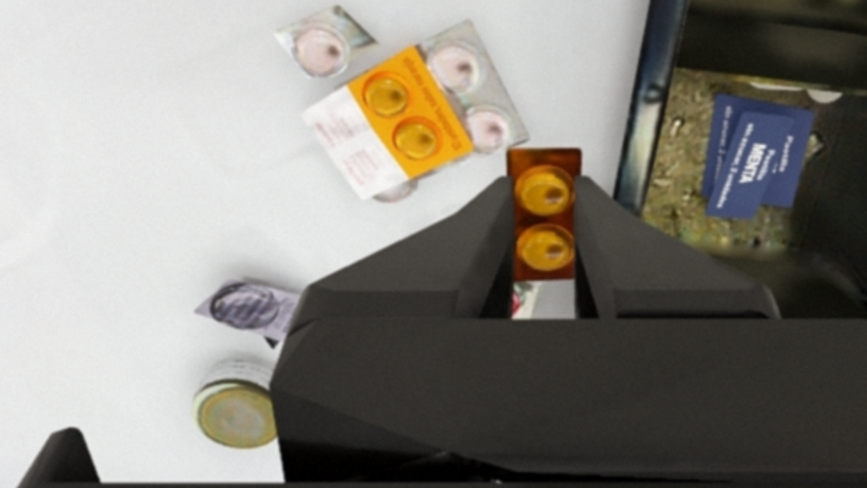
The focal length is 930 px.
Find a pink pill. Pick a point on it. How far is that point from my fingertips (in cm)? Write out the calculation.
Where the fingertips would meet: pixel (544, 203), depth ≈ 18.6 cm
Pink pill: pixel (330, 49), depth ≈ 22.2 cm
Forward = object depth − fingertip depth = 22.2 − 18.6 = 3.6 cm
Right of the fingertips ≈ -5.2 cm
Down from the fingertips ≈ -3.5 cm
Distance = √(forward² + right² + down²) = √(3.6² + (-5.2)² + (-3.5)²) = 7.2 cm
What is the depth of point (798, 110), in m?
0.23
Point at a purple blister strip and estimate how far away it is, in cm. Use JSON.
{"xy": [256, 300], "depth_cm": 25.4}
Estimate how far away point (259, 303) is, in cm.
25.5
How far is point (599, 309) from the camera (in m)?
0.13
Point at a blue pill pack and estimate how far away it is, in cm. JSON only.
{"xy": [753, 177], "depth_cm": 23.7}
